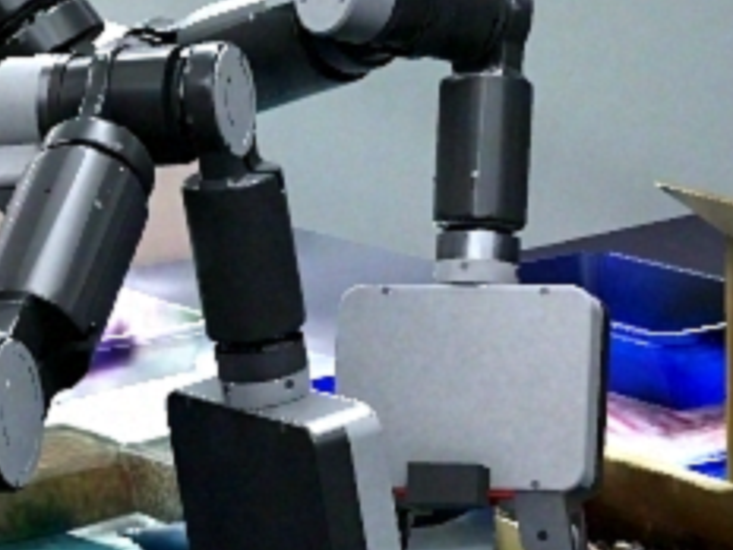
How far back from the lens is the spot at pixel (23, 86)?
9.8 feet
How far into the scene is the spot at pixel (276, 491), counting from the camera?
9.9 feet
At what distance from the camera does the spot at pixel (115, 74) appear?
9.8 feet
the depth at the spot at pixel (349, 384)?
10.8 feet
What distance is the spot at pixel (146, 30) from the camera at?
11.3 feet
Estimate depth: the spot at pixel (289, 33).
10.9 feet
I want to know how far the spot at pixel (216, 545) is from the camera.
10.1 feet
